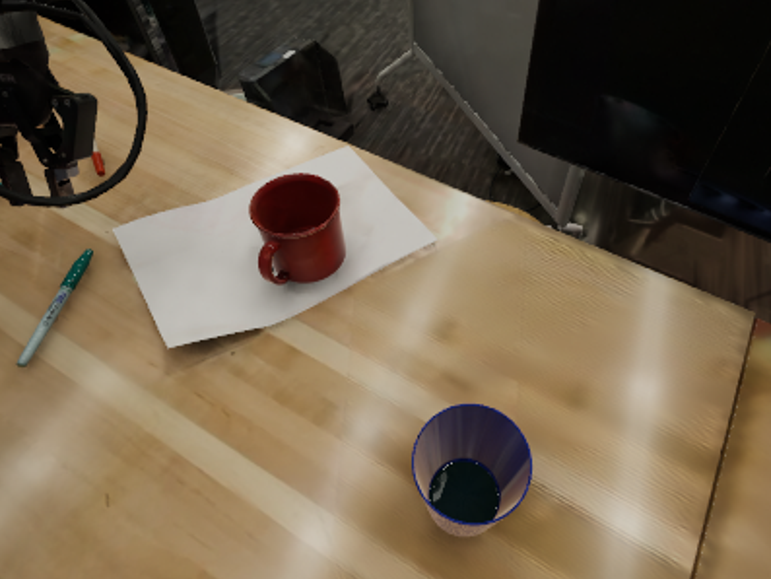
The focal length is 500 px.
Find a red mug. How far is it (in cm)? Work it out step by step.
Pixel: (298, 224)
Opposite edges: (290, 175), (304, 283)
Size in the image = √((304 − 290)² + (283 − 175)²) = 109 px
Real size ≈ 11.3 cm
Distance = focal length × real size / size in the image = 500 × 11.3 / 109 = 51.8 cm
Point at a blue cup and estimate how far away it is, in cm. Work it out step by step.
Pixel: (496, 463)
Opposite edges: (436, 413), (504, 516)
Size in the image = √((504 − 436)² + (516 − 413)²) = 123 px
Real size ≈ 9.3 cm
Distance = focal length × real size / size in the image = 500 × 9.3 / 123 = 37.8 cm
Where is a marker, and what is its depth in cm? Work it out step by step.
Pixel: (24, 356)
Opposite edges: (20, 367), (67, 287)
Size in the image = √((67 − 20)² + (367 − 287)²) = 93 px
Real size ≈ 8.8 cm
Distance = focal length × real size / size in the image = 500 × 8.8 / 93 = 47.3 cm
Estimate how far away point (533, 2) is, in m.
1.369
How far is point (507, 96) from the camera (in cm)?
164.9
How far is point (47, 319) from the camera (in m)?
0.493
